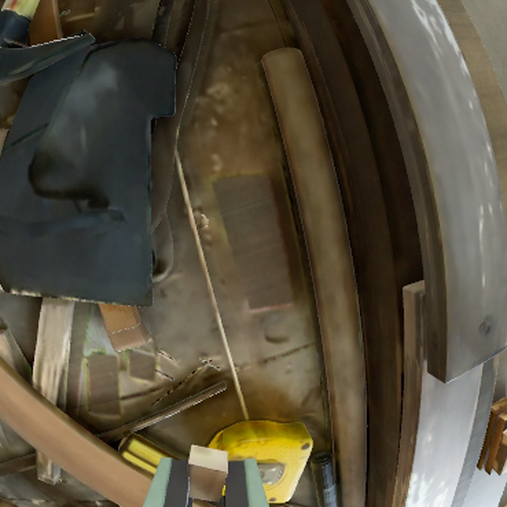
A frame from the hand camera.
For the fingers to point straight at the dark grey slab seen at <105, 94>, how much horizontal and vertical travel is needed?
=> 54 mm left, 168 mm up.
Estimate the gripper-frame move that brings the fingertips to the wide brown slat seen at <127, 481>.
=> 56 mm left, 63 mm down, 54 mm forward.
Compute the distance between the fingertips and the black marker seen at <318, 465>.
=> Approx. 108 mm.
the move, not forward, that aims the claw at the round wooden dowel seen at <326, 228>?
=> 56 mm right, 99 mm up.
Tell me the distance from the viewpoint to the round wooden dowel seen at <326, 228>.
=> Approx. 150 mm.
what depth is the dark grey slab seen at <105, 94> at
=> Approx. 144 mm.
